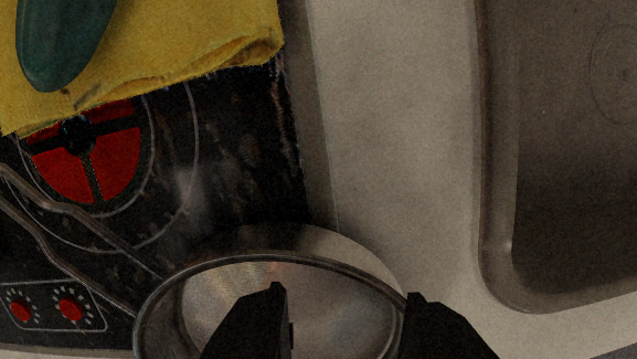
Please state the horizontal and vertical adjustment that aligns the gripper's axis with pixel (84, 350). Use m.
To center pixel (84, 350) on the tool axis, the gripper moves 0.123 meters to the left and 0.066 meters down.
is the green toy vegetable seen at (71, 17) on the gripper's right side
No.
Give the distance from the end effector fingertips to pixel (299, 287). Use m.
About 0.048 meters.
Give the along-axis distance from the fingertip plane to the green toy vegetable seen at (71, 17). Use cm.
Approximately 1.7 centimeters.
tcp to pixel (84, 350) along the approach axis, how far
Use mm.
That'd be 43 millimeters.
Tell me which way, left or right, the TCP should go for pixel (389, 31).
Hmm, right.
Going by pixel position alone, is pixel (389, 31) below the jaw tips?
No.
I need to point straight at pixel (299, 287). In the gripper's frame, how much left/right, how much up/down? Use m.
It's 0.014 meters to the left and 0.020 meters down in the gripper's frame.
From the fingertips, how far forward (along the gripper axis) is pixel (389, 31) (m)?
I'd say 0.049 meters.
